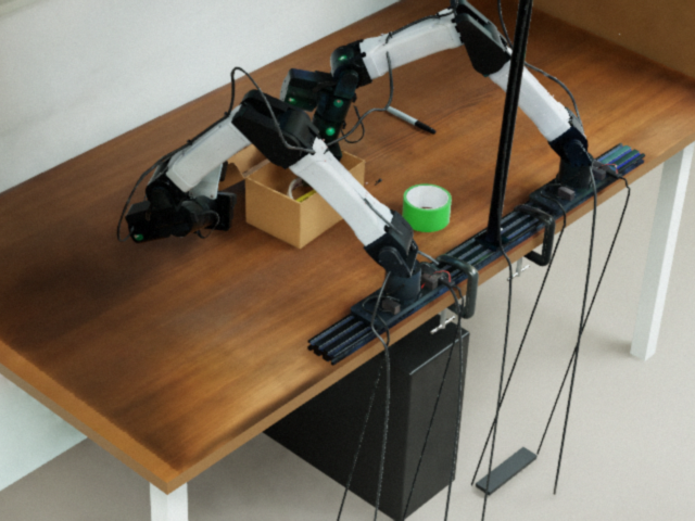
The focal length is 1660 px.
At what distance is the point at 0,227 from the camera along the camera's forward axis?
3.07m

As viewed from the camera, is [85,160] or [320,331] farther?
[85,160]

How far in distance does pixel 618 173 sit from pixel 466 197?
0.977ft

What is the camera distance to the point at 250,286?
2956 millimetres

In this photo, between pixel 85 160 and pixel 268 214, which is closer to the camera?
pixel 268 214

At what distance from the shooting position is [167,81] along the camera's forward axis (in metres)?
3.38

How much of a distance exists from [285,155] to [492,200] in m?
0.45

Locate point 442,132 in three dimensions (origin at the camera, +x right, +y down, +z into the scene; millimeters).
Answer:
(194, -261, 3392)

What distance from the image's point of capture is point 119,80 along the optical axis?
10.739ft

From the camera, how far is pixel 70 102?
3.20 m

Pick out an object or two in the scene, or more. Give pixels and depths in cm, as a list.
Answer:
- green tape roll (429, 198): 316.2 cm

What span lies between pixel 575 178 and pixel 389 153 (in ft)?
1.28

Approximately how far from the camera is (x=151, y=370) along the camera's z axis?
276.0 cm

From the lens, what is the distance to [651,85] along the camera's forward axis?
3576 millimetres

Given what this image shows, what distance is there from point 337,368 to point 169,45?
0.90 metres

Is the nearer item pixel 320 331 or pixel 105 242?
pixel 320 331

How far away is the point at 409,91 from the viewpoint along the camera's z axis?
3.52 m

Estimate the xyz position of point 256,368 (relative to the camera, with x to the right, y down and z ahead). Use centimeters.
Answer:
(-15.2, 18.1, 277.5)
